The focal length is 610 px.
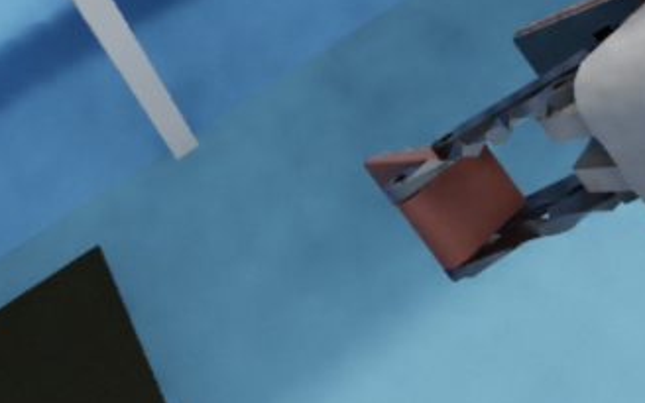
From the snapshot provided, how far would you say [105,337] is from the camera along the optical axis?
0.72 m

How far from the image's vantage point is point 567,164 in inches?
28.44

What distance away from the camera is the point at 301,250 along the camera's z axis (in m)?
0.74

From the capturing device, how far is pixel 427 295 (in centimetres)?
66.7

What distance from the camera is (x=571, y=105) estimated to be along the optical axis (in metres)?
0.14

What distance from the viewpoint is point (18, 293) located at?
2.653 ft

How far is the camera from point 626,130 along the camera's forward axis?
127 mm

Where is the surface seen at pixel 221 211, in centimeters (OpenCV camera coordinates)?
(-14.0, 1.0, 80.7)

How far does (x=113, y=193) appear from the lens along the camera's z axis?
880mm

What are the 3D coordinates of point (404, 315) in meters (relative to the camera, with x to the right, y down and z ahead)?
(0.079, 0.114, 0.661)

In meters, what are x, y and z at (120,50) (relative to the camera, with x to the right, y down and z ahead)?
(-0.258, -0.193, 0.732)

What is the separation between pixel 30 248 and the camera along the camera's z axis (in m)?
0.85
